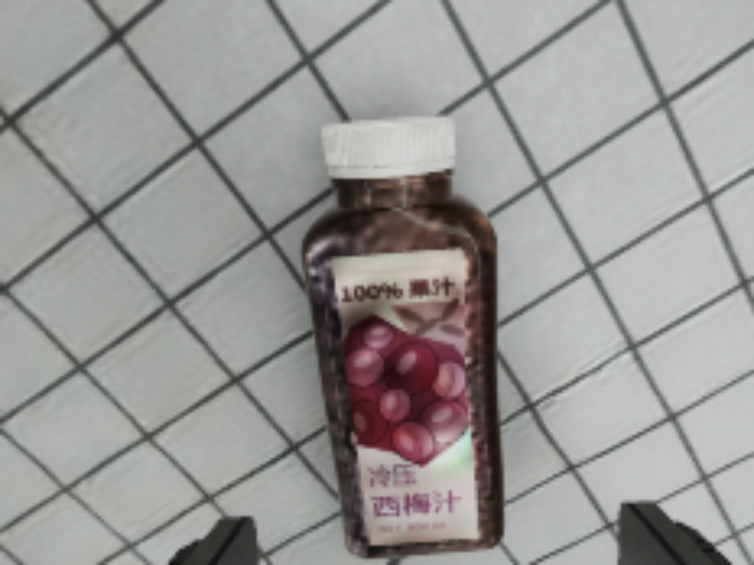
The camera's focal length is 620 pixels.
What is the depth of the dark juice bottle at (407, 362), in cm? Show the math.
Real span ~ 6.1 cm
Edge pixels: (318, 370), (496, 356)
Span in the image = sqrt((496 - 318)**2 + (370 - 356)**2) = 179 px
Depth = focal length * real span / span in the image = 620 * 6.1 / 179 = 21.1 cm
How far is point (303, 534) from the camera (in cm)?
28.5
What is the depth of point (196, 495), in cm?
27.5
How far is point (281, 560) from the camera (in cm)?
28.8
